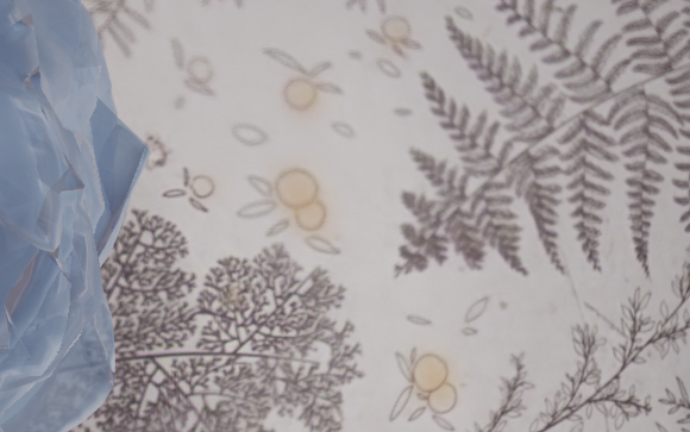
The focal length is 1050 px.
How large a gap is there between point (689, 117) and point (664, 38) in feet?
0.082

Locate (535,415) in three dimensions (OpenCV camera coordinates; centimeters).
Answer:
(5.2, 5.5, 28.6)

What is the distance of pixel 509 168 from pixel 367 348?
6.6cm

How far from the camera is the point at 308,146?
263mm

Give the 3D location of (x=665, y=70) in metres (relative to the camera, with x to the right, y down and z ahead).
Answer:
(0.097, -0.044, 0.317)

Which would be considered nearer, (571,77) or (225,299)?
(225,299)

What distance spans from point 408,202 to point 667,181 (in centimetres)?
8.9

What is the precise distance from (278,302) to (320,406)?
1.10 inches

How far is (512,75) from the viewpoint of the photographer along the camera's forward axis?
0.960ft

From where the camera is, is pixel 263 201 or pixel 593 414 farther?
pixel 593 414

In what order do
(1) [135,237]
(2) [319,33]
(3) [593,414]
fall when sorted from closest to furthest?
(1) [135,237] → (2) [319,33] → (3) [593,414]

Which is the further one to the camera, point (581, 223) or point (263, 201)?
point (581, 223)

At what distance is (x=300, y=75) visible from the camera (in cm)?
26.4

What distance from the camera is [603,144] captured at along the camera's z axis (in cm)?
30.5

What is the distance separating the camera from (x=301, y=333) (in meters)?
0.258

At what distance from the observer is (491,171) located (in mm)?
287

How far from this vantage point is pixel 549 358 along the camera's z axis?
0.290 metres

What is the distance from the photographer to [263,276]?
25.5 centimetres

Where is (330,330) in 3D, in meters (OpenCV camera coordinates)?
(-0.004, 0.029, 0.262)

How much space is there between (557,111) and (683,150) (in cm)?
4.7

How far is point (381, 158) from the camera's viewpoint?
272 mm

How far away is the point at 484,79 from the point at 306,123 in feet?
0.184

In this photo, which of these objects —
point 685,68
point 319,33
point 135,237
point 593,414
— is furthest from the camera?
point 685,68
